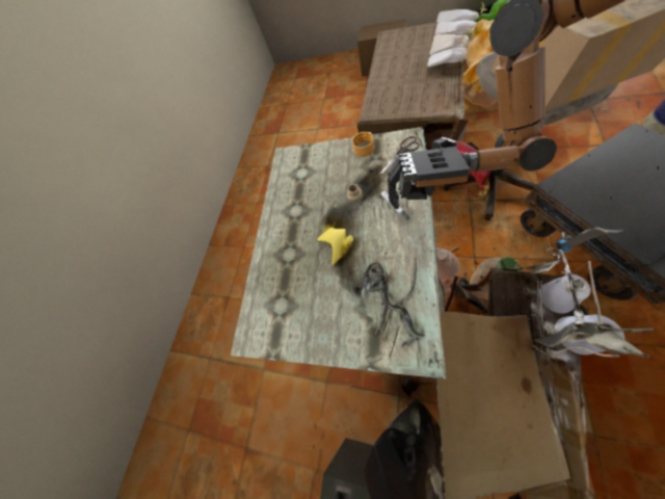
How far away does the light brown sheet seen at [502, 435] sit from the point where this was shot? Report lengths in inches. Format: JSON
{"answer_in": 29.8}
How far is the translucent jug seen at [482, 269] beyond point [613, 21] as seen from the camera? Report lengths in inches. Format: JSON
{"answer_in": 18.2}
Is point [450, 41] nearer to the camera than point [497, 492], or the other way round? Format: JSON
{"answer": "point [497, 492]"}
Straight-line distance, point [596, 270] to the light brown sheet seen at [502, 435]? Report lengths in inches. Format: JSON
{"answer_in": 37.0}
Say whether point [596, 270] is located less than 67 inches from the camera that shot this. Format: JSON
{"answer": true}
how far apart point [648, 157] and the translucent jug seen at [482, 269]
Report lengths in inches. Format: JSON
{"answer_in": 31.3}
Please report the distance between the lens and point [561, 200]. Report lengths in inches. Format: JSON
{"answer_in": 40.4}
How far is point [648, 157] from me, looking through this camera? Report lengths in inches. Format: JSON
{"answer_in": 39.7}
